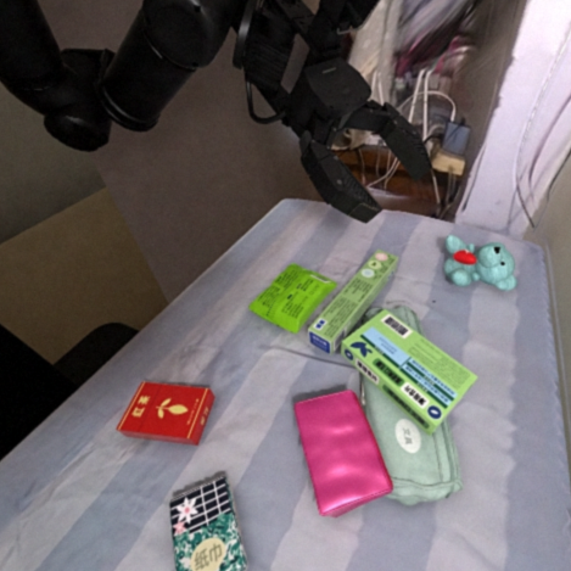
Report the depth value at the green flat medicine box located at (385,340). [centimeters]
33.7 cm.
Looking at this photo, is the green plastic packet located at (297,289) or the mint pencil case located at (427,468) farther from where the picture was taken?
The green plastic packet.
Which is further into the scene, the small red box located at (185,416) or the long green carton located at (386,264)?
The long green carton.
